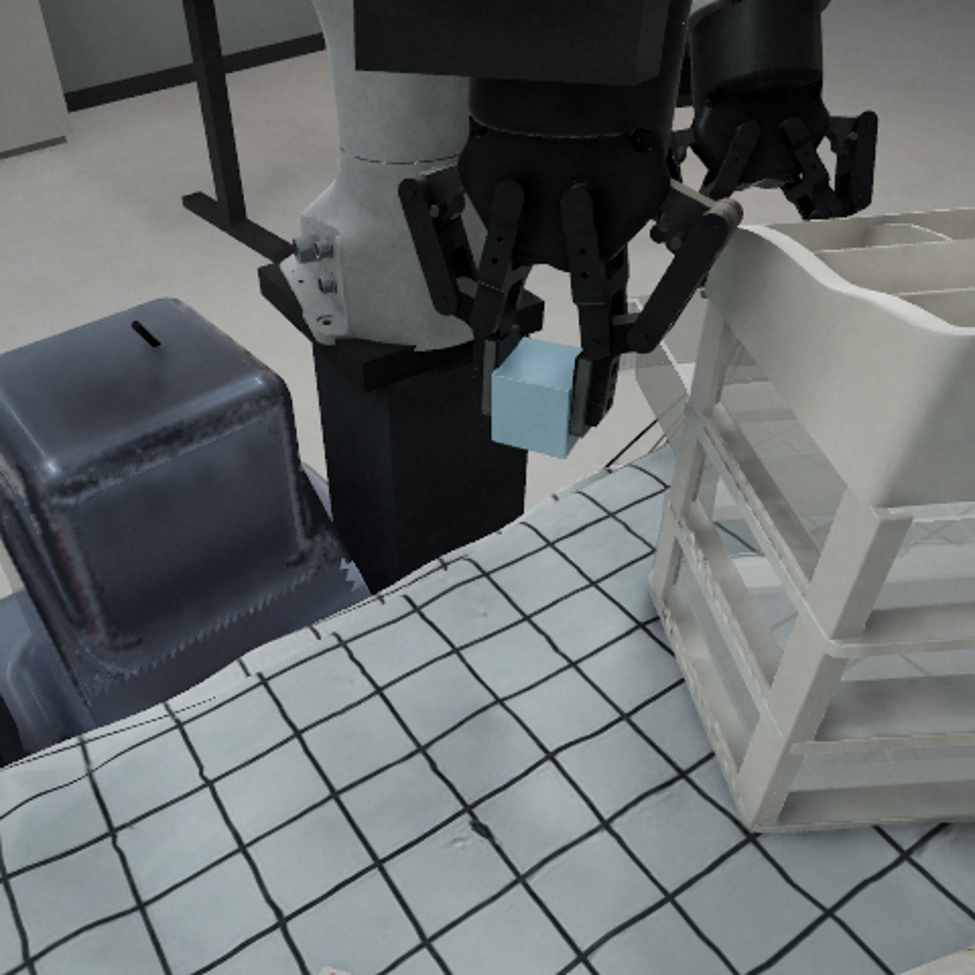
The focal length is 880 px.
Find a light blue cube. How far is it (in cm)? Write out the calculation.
Location: (523, 393)
Edges: (533, 450), (538, 339)
Apparent size = √((538 − 533)² + (450 − 339)²) = 111 px
Actual size ≈ 5.0 cm
Depth = focal length × actual size / apparent size = 880 × 5.0 / 111 = 39.6 cm
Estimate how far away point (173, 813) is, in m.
0.411
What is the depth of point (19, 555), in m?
0.680
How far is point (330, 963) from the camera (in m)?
0.356
